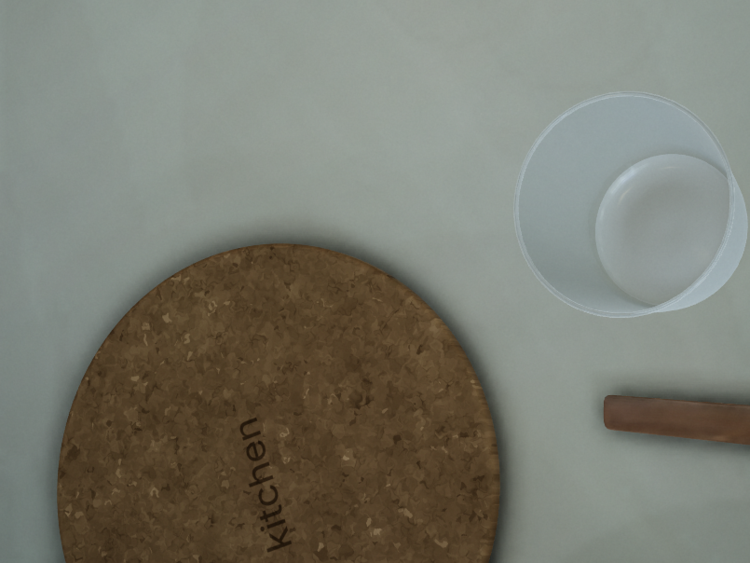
**Question:** How broad is the clear glass? No need to be exact.
**Answer:** That'd be about 3in.

**Question:** For this image, determine the depth of the spatula. No need to be exact.
**Answer:** It's roughly 25in from the lens.

**Question:** What's the distance from my viewpoint to the clear glass? No need to be exact.
**Answer:** About 26in from the camera.

